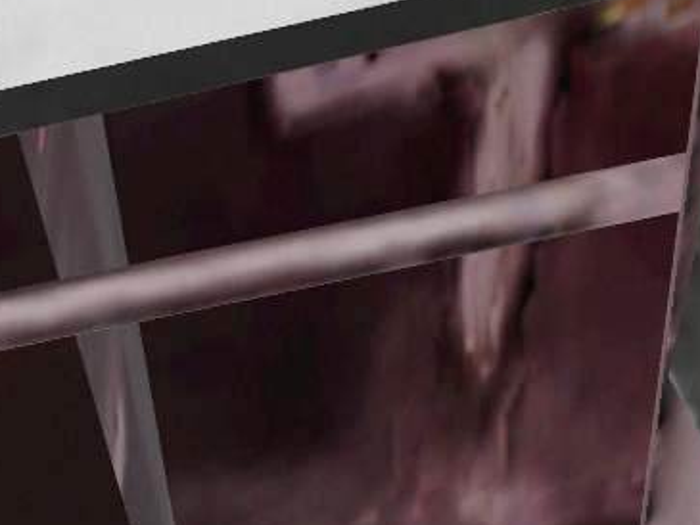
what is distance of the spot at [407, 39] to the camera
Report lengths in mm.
roughly 370 mm
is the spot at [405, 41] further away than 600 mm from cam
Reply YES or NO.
NO
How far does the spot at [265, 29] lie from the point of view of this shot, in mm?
roughly 362 mm
